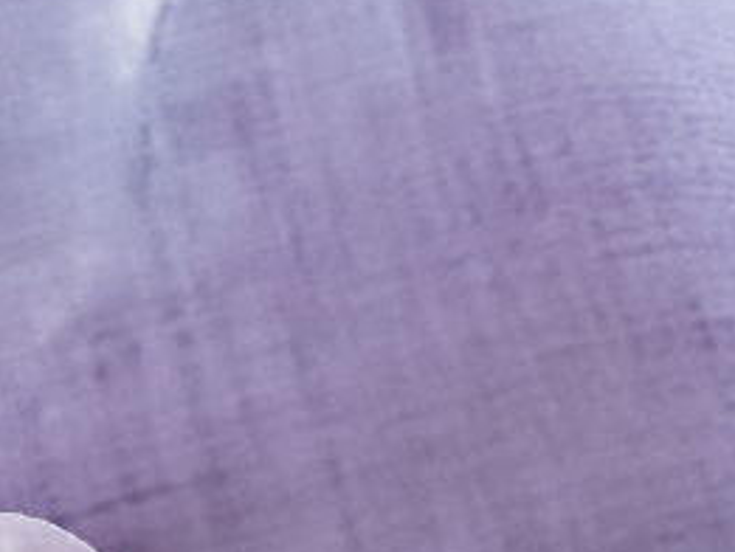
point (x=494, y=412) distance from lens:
0.688m
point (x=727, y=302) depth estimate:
0.702m
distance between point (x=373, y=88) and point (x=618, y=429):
0.097m
